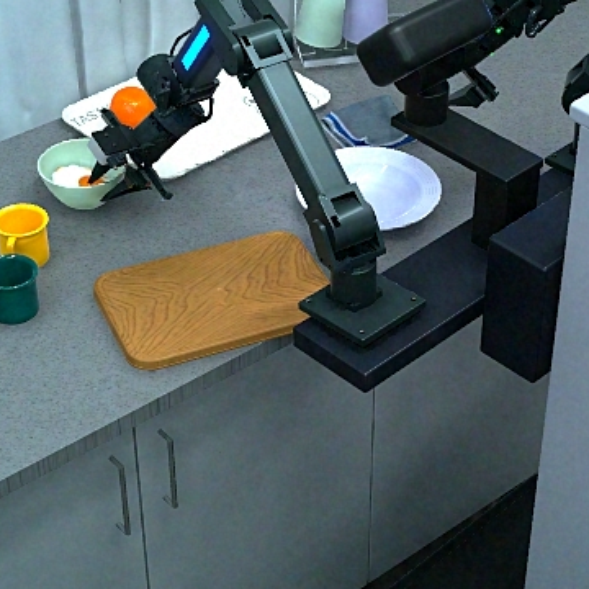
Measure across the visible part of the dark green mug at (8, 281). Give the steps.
Real size ≈ 10.1 cm
Endpoints: (7, 253), (11, 325)
Size in the image = √((11 - 7)² + (325 - 253)²) = 72 px
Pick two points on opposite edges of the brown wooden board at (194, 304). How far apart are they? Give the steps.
Real size ≈ 32.1 cm
Endpoints: (108, 326), (323, 273)
Size in the image = √((323 - 108)² + (326 - 273)²) = 221 px
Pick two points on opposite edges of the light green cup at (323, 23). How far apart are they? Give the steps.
Real size ≈ 8.1 cm
Endpoints: (296, 23), (343, 23)
Size in the image = 343 - 296 = 47 px
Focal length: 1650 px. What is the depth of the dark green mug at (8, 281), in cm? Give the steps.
Depth = focal length × real size / size in the image = 1650 × 10.1 / 72 = 231.5 cm
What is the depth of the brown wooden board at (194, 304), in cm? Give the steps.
Depth = focal length × real size / size in the image = 1650 × 32.1 / 221 = 239.7 cm
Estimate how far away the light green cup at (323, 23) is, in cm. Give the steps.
Depth = focal length × real size / size in the image = 1650 × 8.1 / 47 = 284.4 cm
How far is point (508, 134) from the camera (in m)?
2.759
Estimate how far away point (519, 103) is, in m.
2.837
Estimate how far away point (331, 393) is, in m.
2.528
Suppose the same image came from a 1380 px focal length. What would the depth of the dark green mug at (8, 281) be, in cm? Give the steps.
Depth = focal length × real size / size in the image = 1380 × 10.1 / 72 = 193.6 cm
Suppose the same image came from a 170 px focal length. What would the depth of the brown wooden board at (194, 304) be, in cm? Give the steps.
Depth = focal length × real size / size in the image = 170 × 32.1 / 221 = 24.7 cm
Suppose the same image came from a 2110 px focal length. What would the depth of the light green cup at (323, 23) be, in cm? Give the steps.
Depth = focal length × real size / size in the image = 2110 × 8.1 / 47 = 363.6 cm
